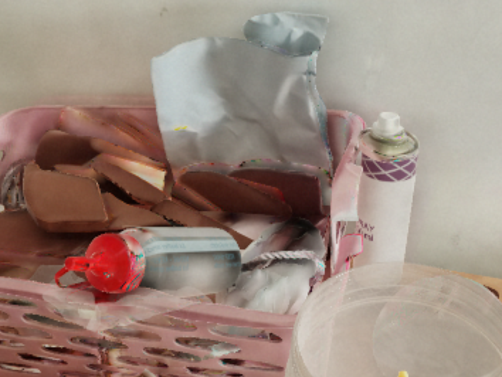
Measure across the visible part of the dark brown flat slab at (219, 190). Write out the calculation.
Actual size ≈ 9.5 cm
Opposite edges: (171, 188), (269, 194)
Size in pixels = √((269 − 171)² + (194 − 188)²) = 98 px
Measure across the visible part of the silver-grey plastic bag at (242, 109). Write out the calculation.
Actual size ≈ 14.5 cm
Opposite edges: (157, 112), (326, 107)
Size in pixels = √((326 − 157)² + (112 − 107)²) = 169 px
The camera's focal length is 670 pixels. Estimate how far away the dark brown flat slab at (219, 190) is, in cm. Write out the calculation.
Depth = focal length × actual size ÷ size in pixels = 670 × 9.5 ÷ 98 = 64.9 cm
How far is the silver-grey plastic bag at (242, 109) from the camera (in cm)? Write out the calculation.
Depth = focal length × actual size ÷ size in pixels = 670 × 14.5 ÷ 169 = 57.5 cm
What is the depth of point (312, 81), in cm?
55.0
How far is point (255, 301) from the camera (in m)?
0.50
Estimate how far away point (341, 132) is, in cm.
59.6
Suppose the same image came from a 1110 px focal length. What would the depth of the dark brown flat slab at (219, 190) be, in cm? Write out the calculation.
Depth = focal length × actual size ÷ size in pixels = 1110 × 9.5 ÷ 98 = 107.6 cm
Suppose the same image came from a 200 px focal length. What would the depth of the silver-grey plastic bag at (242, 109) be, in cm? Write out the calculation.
Depth = focal length × actual size ÷ size in pixels = 200 × 14.5 ÷ 169 = 17.2 cm
